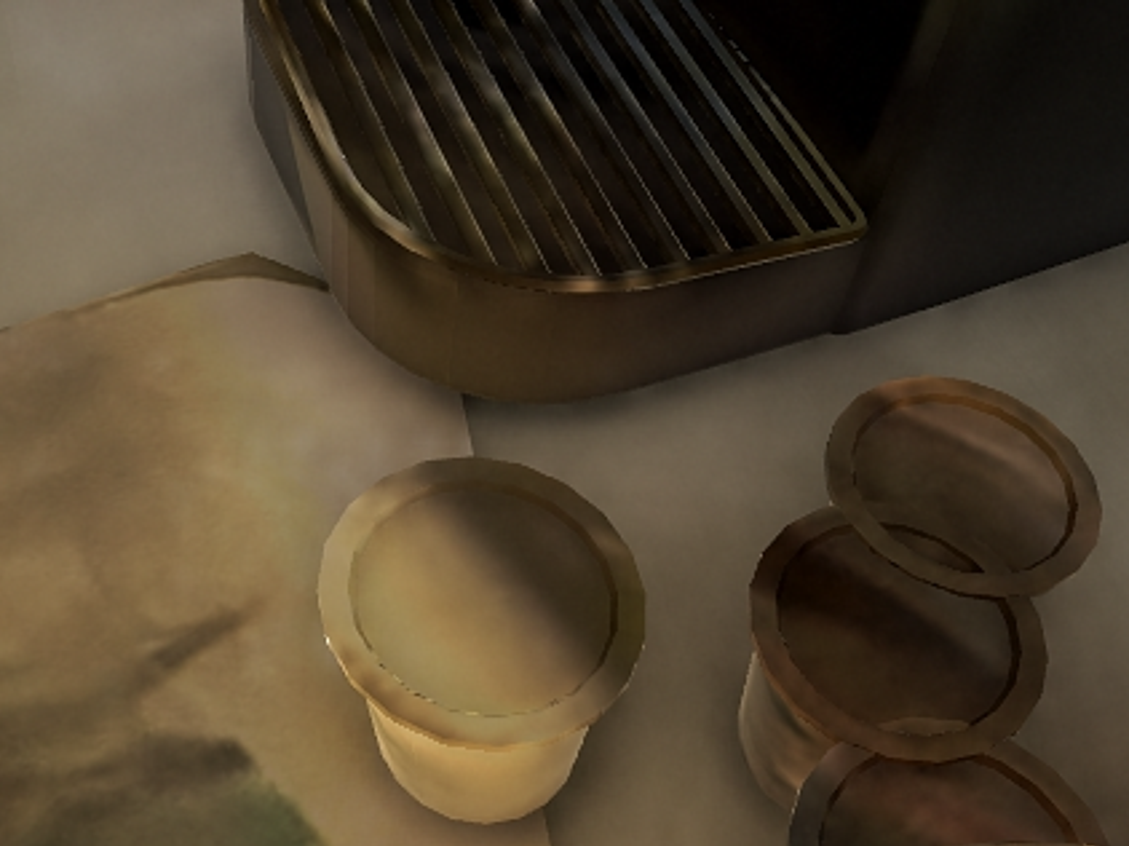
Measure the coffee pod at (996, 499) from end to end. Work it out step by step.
Actual size ~ 5.3 cm
Endpoints: (829, 436), (1096, 538)
Size in the image = sqrt((1096 - 829)**2 + (538 - 436)**2) = 286 px
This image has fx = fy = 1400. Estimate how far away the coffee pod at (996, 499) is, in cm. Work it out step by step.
Distance from the camera = focal length * actual size / size in the image = 1400 * 5.3 / 286 = 25.9 cm
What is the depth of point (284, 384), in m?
0.320
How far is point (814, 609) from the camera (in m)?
0.249
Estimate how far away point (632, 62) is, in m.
0.351
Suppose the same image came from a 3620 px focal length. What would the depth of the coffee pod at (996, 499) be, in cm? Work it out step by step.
Distance from the camera = focal length * actual size / size in the image = 3620 * 5.3 / 286 = 67.1 cm
